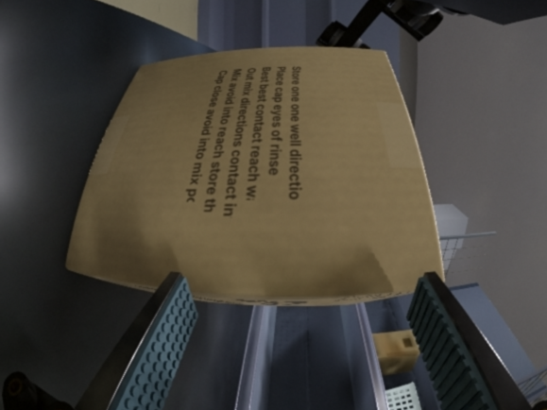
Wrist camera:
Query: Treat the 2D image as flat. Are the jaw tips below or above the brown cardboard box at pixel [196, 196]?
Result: below
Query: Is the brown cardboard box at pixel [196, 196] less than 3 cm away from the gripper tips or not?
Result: no
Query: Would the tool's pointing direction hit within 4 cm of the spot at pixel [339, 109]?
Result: no
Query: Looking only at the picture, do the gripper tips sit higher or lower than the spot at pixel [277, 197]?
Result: lower
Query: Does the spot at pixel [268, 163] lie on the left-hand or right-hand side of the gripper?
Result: left
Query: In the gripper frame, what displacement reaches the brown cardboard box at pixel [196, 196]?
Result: left 5.5 cm, up 2.4 cm, forward 3.5 cm
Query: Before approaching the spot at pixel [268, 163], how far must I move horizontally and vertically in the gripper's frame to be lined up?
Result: left 1.8 cm, up 3.7 cm
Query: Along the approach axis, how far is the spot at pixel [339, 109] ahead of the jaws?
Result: 7.7 cm
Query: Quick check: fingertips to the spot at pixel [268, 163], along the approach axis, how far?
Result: 4.8 cm
